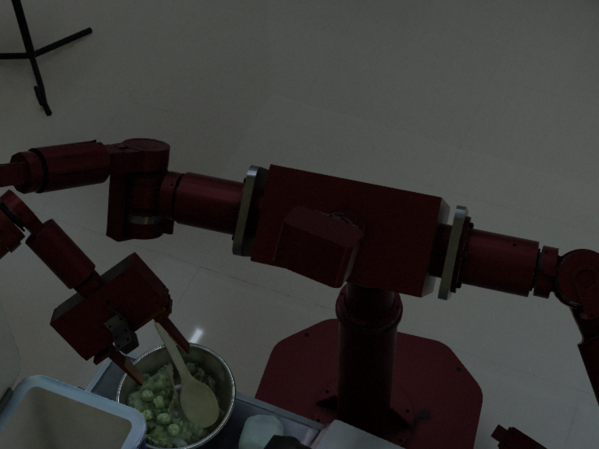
### Taking depth into account, what's the distance between the steel bowl at (228, 400) and the cream rice paddle at (203, 411)? Answer in cm.
5 cm

### Depth reading at the cream rice paddle at (203, 411)? Answer in cm.
180 cm

### If I'm looking through this camera, how far away is the point at (423, 239)? Answer in cm.
159 cm

### How far off is the point at (428, 201) from whoever took this picture? Answer in cm.
159 cm

### how far is the point at (368, 430) from the point at (394, 316) in real life
Answer in cm.
44 cm

### The steel bowl at (228, 400) is how far from the camera? Answer in cm.
181 cm

